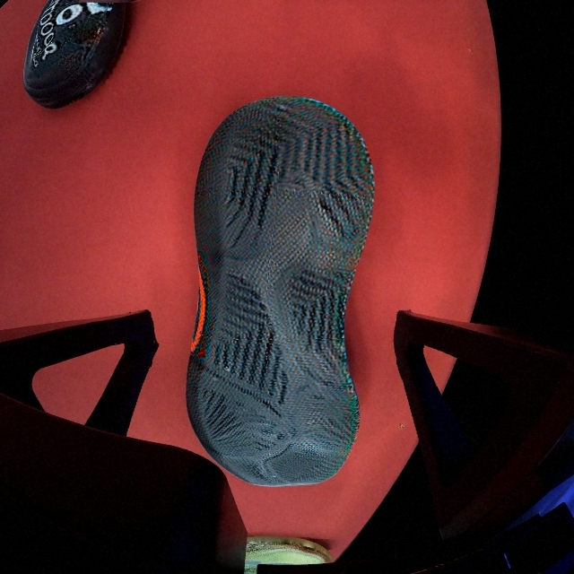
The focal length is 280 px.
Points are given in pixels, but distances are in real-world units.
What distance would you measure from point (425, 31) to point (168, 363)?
1.119 feet

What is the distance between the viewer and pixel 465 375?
187 mm

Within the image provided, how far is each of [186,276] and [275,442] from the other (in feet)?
0.381

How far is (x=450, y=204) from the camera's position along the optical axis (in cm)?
17.6

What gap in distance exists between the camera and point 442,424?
0.216ft

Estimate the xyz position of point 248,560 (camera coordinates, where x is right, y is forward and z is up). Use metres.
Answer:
(-0.041, 0.190, -0.295)

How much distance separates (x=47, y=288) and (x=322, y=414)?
0.668 feet

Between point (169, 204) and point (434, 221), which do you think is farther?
point (434, 221)

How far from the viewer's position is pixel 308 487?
204 millimetres

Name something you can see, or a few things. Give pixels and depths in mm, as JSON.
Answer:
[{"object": "upturned dark grey sneaker", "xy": [269, 236], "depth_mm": 127}]

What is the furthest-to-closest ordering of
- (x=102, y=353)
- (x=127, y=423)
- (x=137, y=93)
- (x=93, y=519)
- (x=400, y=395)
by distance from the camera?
(x=400, y=395), (x=102, y=353), (x=137, y=93), (x=127, y=423), (x=93, y=519)

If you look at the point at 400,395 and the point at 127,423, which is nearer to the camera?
the point at 127,423

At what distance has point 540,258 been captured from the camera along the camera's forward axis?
0.135 meters

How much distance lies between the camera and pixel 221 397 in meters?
0.143

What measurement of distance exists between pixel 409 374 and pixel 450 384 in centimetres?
16.8

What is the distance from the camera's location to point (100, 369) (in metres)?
0.159

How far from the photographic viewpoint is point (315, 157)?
0.392 ft

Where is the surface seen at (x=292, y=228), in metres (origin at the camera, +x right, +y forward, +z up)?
(0.003, 0.127, 0.028)
